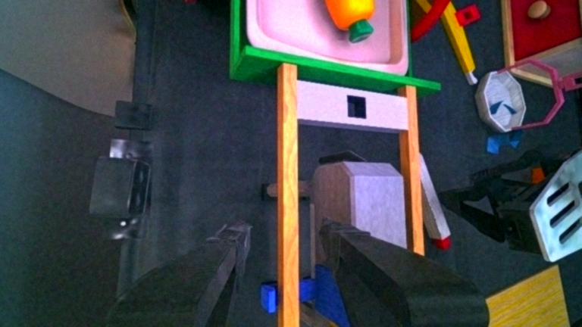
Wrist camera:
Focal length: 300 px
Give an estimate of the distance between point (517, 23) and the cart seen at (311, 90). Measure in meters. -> About 0.490 meters.
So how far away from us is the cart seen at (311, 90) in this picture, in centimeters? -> About 20.4 centimeters.
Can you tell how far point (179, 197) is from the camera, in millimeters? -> About 281 millimeters.
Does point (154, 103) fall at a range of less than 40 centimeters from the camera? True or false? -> True.
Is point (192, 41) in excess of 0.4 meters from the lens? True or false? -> False.
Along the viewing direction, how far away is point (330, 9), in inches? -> About 9.6 inches.
